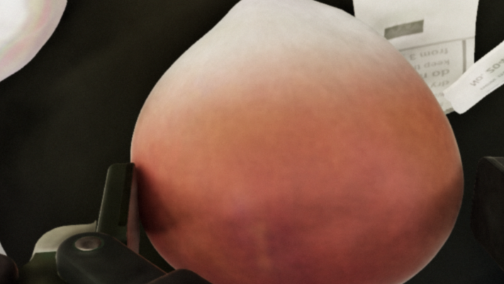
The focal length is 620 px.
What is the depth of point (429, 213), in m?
0.137
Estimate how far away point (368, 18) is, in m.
0.176
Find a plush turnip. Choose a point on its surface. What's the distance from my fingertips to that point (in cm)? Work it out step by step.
Where the fingertips would meet: pixel (295, 172), depth ≈ 17.1 cm
Plush turnip: pixel (309, 120), depth ≈ 13.6 cm
Ahead = object depth - fingertip depth = 13.6 - 17.1 = -3.5 cm
Right of the fingertips ≈ -0.4 cm
Down from the fingertips ≈ -1.6 cm
Total distance = sqrt(ahead^2 + right^2 + down^2) = sqrt((-3.5)^2 + (-0.4)^2 + (-1.6)^2) = 3.9 cm
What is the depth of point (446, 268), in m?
0.232
